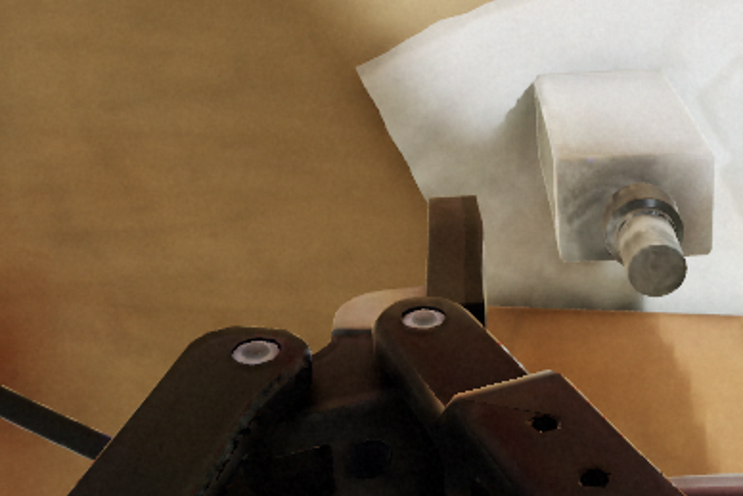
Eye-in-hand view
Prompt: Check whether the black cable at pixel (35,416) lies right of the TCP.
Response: No

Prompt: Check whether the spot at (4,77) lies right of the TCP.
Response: No

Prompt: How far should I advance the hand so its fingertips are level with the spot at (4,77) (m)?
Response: 0.09 m

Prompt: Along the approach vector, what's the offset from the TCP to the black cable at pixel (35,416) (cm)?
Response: 5 cm

